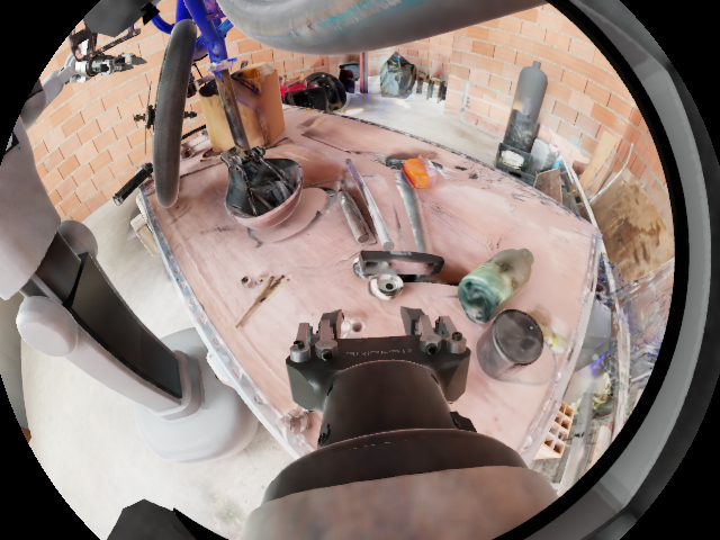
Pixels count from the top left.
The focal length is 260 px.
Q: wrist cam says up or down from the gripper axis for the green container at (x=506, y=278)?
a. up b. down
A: a. up
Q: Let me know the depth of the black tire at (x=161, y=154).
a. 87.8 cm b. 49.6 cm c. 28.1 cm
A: c. 28.1 cm
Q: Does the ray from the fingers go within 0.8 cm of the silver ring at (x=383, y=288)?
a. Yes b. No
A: b. No
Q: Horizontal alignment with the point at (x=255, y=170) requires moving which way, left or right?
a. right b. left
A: b. left
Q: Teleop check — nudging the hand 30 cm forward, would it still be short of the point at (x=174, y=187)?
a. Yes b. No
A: b. No
